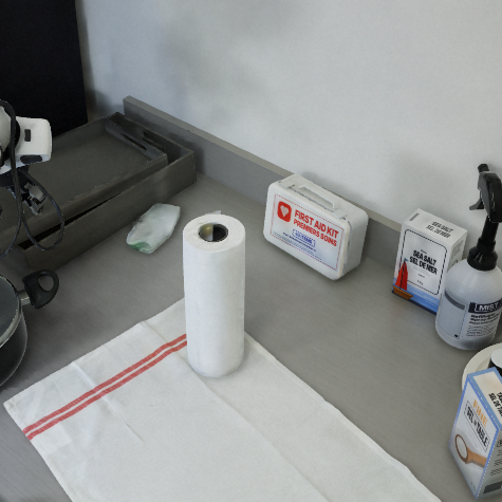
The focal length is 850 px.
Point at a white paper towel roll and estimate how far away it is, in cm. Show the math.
Pixel: (211, 290)
Edges: (185, 293), (244, 293)
Size in the image = 244 − 185 = 59 px
True size ≈ 9.1 cm
Distance = focal length × true size / size in the image = 850 × 9.1 / 59 = 131.1 cm
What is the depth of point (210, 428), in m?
1.325
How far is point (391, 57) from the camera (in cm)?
138.8
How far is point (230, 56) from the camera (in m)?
1.636
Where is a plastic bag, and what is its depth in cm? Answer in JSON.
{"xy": [160, 227], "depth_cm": 169.1}
